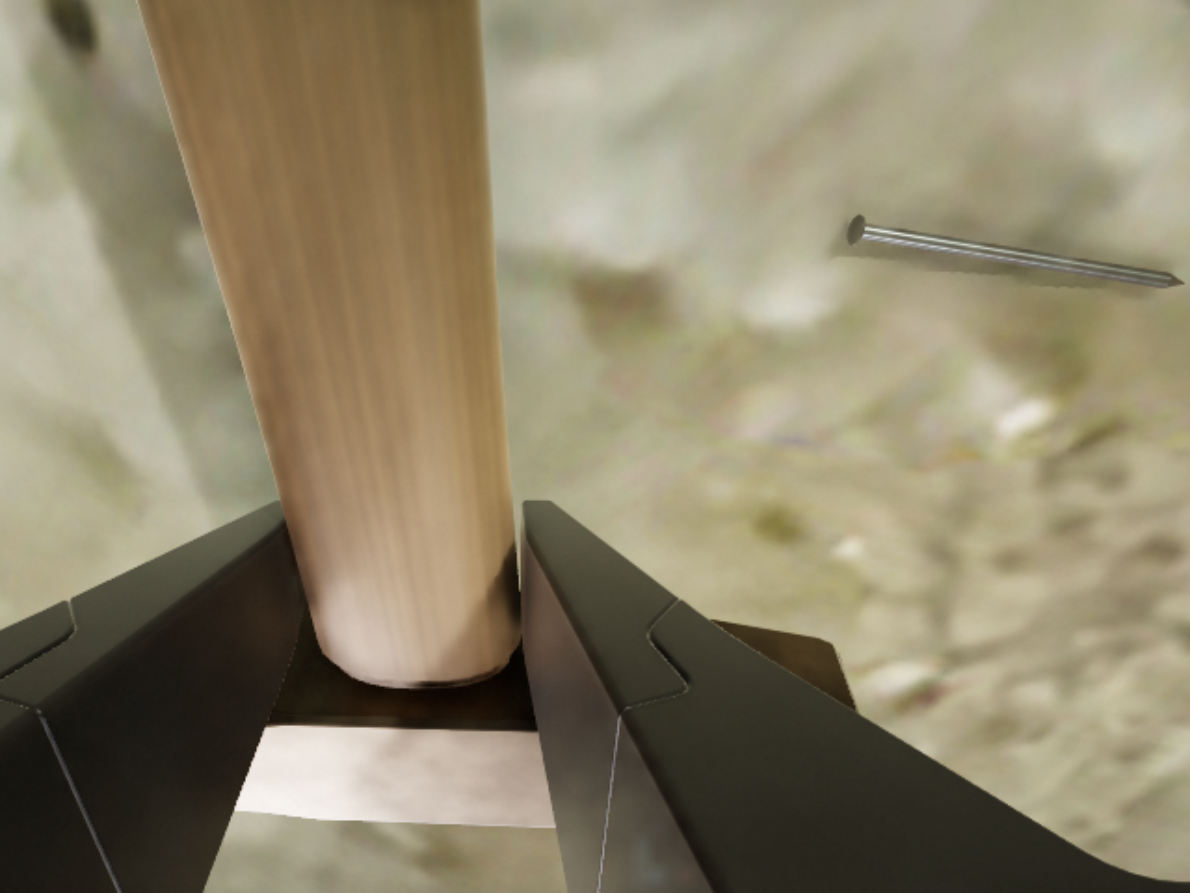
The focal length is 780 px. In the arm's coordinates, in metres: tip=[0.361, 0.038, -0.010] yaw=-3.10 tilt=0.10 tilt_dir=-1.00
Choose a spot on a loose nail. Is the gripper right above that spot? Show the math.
Loose nail: at (984, 248)
Going straight down, the gripper lands at: (451, 427)
Error right in the picture ≈ 0.077 m
Error up in the picture ≈ 0.032 m
Picture right, in the arm's axes = (cos(yaw), sin(yaw)) = (cos(-3.10), sin(-3.10)) = (-0.999, -0.042)
Picture up, in the arm's axes = (-sin(yaw), cos(yaw)) = (0.042, -0.999)
Move = error right × picture right + error up × picture up = 0.077 × (-0.999, -0.042) + 0.032 × (0.042, -0.999) = (-0.076, -0.035) m
Goal = tip + move = (0.361, 0.038) + (-0.076, -0.035) = (0.285, 0.003) m
Distance to move = √((-0.076)² + (-0.035)²) = 0.084 m
Lined up (within 0.02 m)? 0.084 ≥ 0.02, so no
